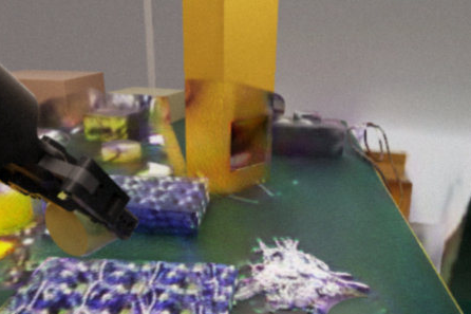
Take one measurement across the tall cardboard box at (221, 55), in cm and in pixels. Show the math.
True size ≈ 15.3 cm
Edges: (183, 55), (275, 55)
Size in the image = 275 − 183 = 92 px
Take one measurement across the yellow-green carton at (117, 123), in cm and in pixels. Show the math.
True size ≈ 13.5 cm
Edges: (84, 127), (139, 121)
Size in the image = √((139 − 84)² + (127 − 121)²) = 55 px
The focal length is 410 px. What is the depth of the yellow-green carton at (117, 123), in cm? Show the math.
Distance from the camera = focal length × true size ÷ size in the image = 410 × 13.5 ÷ 55 = 100.6 cm
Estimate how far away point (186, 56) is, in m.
0.68
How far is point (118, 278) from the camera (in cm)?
42.3
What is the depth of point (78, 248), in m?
0.33
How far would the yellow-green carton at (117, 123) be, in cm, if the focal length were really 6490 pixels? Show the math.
Distance from the camera = focal length × true size ÷ size in the image = 6490 × 13.5 ÷ 55 = 1593.0 cm
